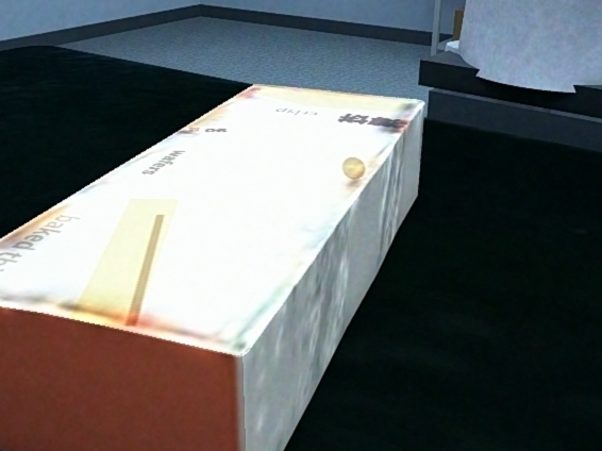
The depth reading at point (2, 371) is 190 mm.
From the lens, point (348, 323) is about 262 mm away.
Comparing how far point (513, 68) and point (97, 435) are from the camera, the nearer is point (97, 435).
